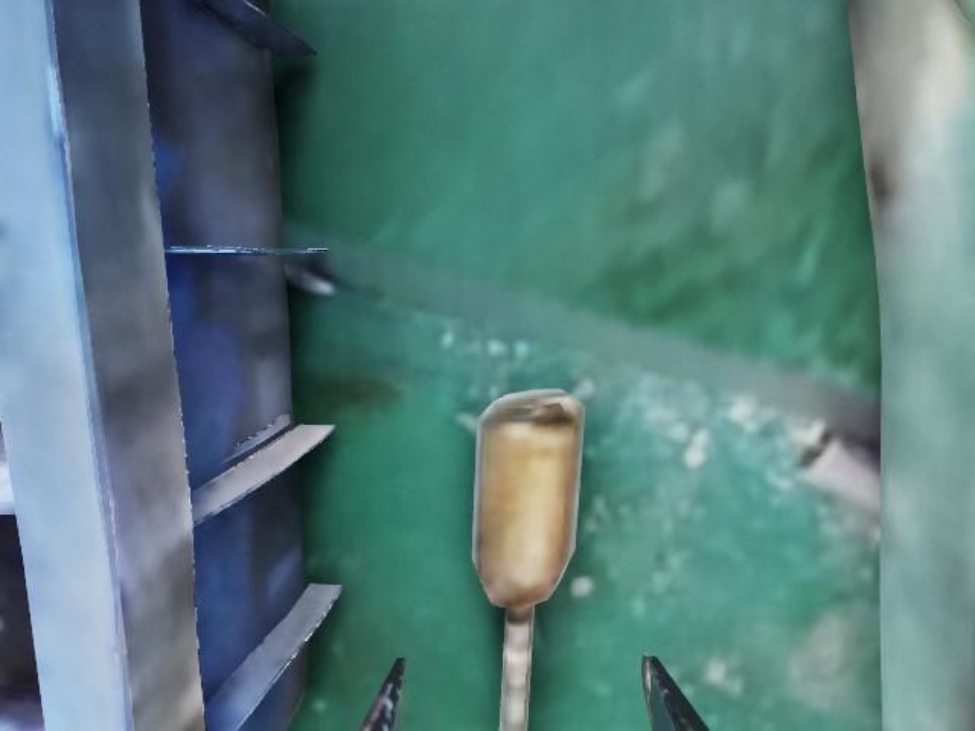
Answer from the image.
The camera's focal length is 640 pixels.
### In which direction and by how much should the end effector translate sideways to align with the spot at (537, 506)? I need it in centimetres.
0.5 cm to the right

### Say which of the amber screwdriver @ (521, 446) and the spot at (297, 571) is closer to the gripper's fingertips.
the amber screwdriver @ (521, 446)

### Is 23 cm more than the distance from the fingertips to the spot at (940, 433)? Yes or no?
yes

### In gripper-forward terms, how far away is the spot at (537, 506) from the tips? I need it in centimetres.
approx. 4.2 cm

